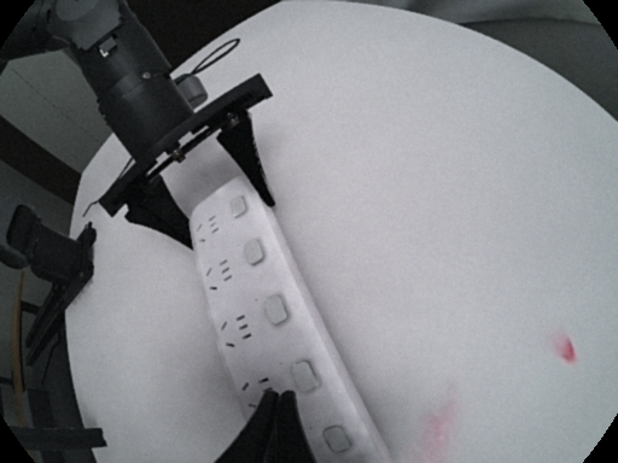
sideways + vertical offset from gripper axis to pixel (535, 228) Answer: right 173 millimeters, up 68 millimeters
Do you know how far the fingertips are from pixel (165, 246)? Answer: approx. 218 millimeters
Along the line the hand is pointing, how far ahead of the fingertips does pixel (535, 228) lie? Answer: approx. 51 millimeters
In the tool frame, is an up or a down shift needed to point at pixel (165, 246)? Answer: up
